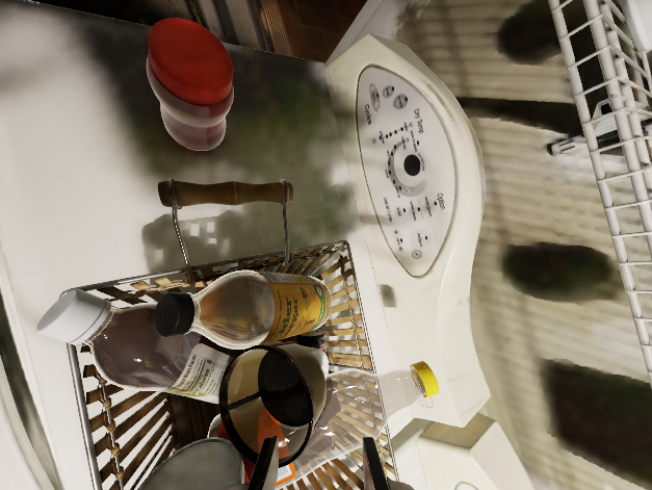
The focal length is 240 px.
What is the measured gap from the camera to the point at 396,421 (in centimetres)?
42.4

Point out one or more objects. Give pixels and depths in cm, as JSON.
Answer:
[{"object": "round strainer", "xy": [276, 365], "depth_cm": 24.6}, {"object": "vinegar bottle", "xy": [227, 313], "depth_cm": 18.4}, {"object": "brown wicker basket", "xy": [172, 197], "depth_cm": 18.2}, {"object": "jar", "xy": [202, 123], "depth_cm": 24.7}]

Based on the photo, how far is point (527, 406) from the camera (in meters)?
0.62

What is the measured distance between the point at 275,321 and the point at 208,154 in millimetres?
245

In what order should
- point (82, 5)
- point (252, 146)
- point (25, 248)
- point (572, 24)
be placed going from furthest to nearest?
point (82, 5)
point (572, 24)
point (252, 146)
point (25, 248)

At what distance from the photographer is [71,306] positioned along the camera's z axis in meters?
0.15

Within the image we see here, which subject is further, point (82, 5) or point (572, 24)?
point (82, 5)

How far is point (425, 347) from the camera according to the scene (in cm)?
41.0

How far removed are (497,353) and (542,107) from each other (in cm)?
58.5

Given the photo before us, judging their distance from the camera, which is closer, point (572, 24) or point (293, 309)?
point (293, 309)

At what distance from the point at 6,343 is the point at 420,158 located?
54.3 cm

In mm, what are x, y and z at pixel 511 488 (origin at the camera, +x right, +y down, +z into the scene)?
(292, 385, 382)

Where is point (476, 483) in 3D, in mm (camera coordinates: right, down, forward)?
(242, 383, 388)

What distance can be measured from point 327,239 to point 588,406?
0.68 metres

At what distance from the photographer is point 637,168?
19.7cm

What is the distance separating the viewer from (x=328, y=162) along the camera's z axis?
421mm

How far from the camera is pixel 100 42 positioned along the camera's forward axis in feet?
0.91

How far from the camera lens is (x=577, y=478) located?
1.881ft
